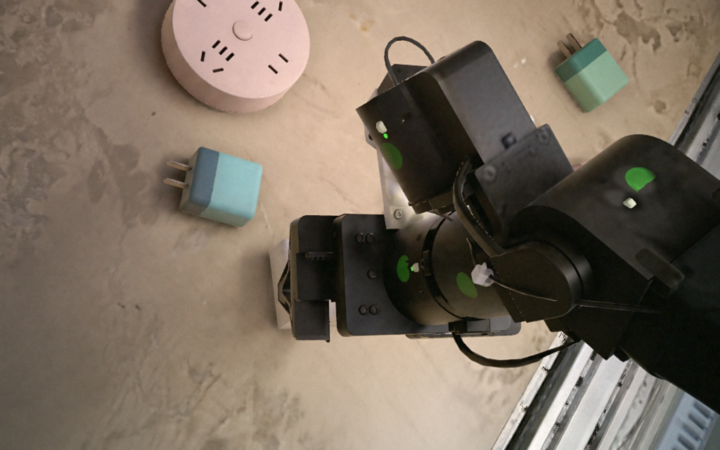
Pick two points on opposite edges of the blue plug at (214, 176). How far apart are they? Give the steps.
Physical size ≈ 4.4 cm
Opposite edges: (203, 217), (221, 152)
Size in the image = sqrt((221 - 203)^2 + (217 - 152)^2) = 67 px
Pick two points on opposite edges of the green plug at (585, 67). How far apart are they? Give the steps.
Physical size ≈ 4.4 cm
Opposite edges: (564, 84), (608, 51)
Size in the image = sqrt((608 - 564)^2 + (84 - 51)^2) = 55 px
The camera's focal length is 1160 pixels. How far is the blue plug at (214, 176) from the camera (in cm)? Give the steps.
Depth = focal length * physical size / size in the image = 1160 * 4.4 / 67 = 76.2 cm
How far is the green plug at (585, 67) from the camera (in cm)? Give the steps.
Depth = focal length * physical size / size in the image = 1160 * 4.4 / 55 = 92.8 cm
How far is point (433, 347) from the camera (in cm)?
81.9
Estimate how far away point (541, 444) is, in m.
0.834
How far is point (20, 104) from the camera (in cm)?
74.4
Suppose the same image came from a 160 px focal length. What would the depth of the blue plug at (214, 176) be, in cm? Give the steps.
Depth = focal length * physical size / size in the image = 160 * 4.4 / 67 = 10.5 cm
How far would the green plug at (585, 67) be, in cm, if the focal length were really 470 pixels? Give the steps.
Depth = focal length * physical size / size in the image = 470 * 4.4 / 55 = 37.6 cm
